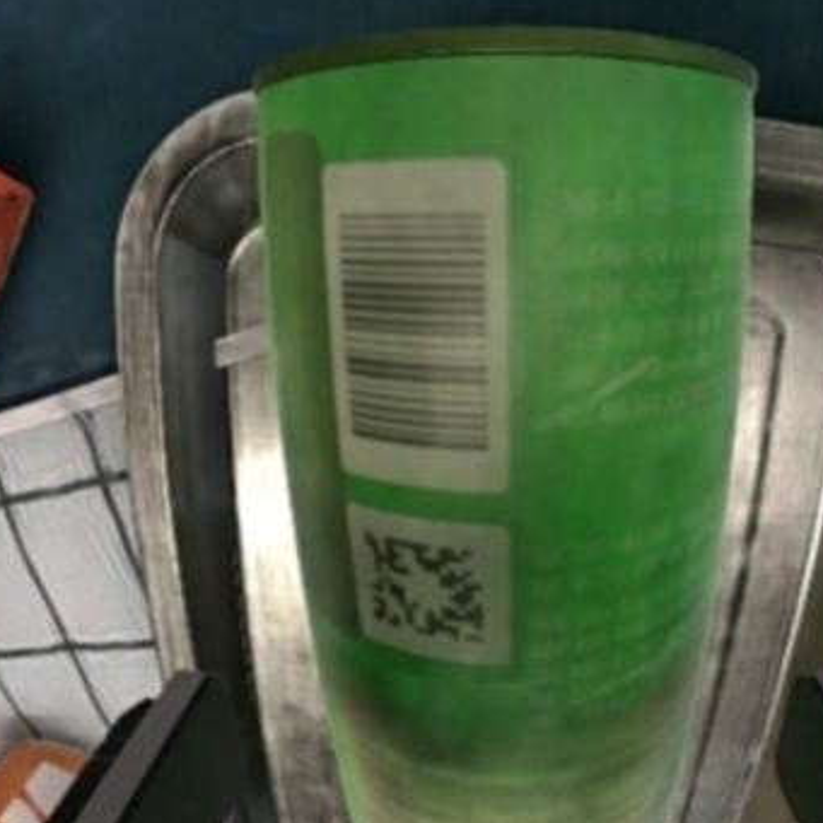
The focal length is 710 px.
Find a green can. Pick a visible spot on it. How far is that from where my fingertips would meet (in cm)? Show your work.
Where the fingertips would meet: pixel (510, 711), depth: about 10.1 cm
Green can: pixel (568, 541), depth: about 7.4 cm
Forward = object depth - fingertip depth = 7.4 - 10.1 = -2.7 cm
Right of the fingertips: about 0.6 cm
Down from the fingertips: about -3.5 cm
Straight-line distance = sqrt(forward^2 + right^2 + down^2) = sqrt((-2.7)^2 + 0.6^2 + (-3.5)^2) = 4.5 cm
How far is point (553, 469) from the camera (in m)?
0.07
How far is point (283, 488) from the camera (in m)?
0.16
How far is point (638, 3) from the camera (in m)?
0.14
